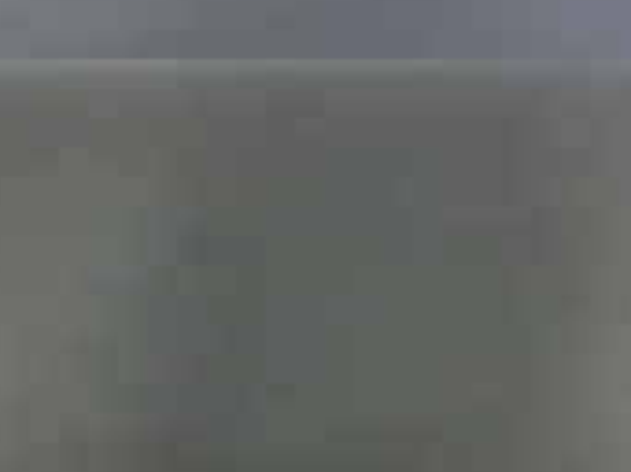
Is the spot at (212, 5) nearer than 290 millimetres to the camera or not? no
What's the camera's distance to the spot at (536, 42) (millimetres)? 446 millimetres
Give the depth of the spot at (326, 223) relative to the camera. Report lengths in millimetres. 143 millimetres
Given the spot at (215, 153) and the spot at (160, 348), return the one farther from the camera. the spot at (215, 153)
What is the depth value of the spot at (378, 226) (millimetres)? 142 millimetres
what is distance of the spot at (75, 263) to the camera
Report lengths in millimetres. 139 millimetres
